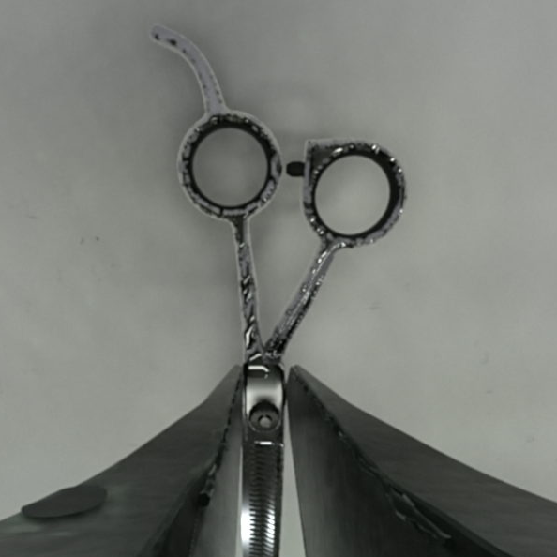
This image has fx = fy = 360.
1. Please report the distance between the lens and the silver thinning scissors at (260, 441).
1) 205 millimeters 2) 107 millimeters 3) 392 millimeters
2) 107 millimeters
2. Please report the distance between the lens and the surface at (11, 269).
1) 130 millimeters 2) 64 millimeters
1) 130 millimeters
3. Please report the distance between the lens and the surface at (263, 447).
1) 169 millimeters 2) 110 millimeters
2) 110 millimeters
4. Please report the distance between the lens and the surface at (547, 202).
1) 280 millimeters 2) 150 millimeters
2) 150 millimeters
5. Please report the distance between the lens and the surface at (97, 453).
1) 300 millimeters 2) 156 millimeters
2) 156 millimeters
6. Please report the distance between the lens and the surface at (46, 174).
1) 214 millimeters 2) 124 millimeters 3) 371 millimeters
2) 124 millimeters
